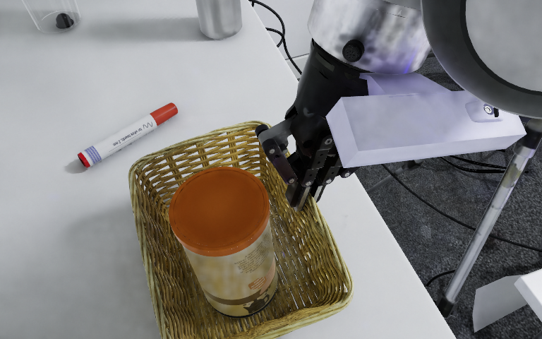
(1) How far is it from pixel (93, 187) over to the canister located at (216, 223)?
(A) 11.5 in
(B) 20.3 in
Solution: A
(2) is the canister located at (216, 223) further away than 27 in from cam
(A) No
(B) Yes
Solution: A
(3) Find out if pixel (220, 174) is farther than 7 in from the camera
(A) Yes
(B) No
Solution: A
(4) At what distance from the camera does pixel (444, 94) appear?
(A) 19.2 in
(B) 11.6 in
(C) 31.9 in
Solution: B
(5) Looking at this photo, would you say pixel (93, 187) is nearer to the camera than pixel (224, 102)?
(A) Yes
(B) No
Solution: A
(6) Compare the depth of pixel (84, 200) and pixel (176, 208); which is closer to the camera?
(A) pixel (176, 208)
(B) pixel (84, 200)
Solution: A
